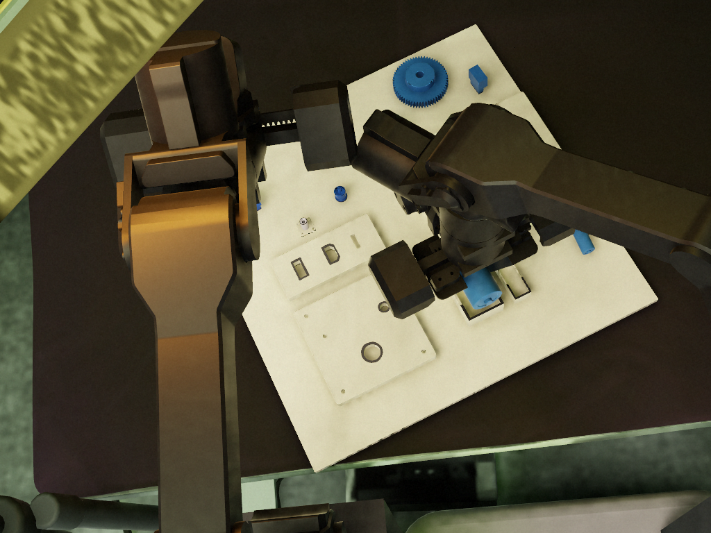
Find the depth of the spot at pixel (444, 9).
The estimated depth of the spot at pixel (444, 9) from the camera is 113.6 cm.
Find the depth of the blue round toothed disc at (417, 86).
The estimated depth of the blue round toothed disc at (417, 86) from the camera is 106.9 cm.
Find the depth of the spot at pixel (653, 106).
The estimated depth of the spot at pixel (653, 106) from the camera is 105.7 cm.
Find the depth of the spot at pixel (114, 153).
The estimated depth of the spot at pixel (114, 153) from the camera is 71.7 cm.
